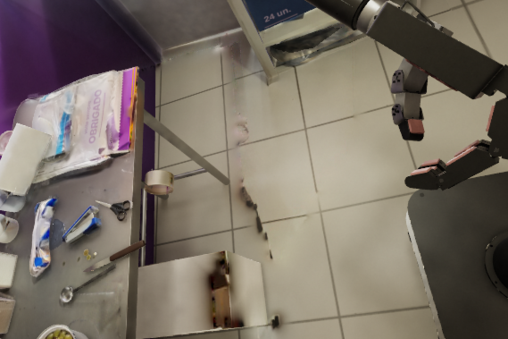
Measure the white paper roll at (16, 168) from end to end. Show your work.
Physical size ≈ 19.2 cm
Edges: (7, 191), (34, 128)
Size in pixels = √((34 − 7)² + (191 − 128)²) = 69 px
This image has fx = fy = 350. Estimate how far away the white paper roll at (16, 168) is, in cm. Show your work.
Depth = focal length × physical size / size in pixels = 350 × 19.2 / 69 = 97.4 cm
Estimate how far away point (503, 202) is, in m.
0.99
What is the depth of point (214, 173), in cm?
166.7
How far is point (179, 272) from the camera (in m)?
1.29
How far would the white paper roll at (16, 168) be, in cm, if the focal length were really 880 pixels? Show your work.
Depth = focal length × physical size / size in pixels = 880 × 19.2 / 69 = 244.9 cm
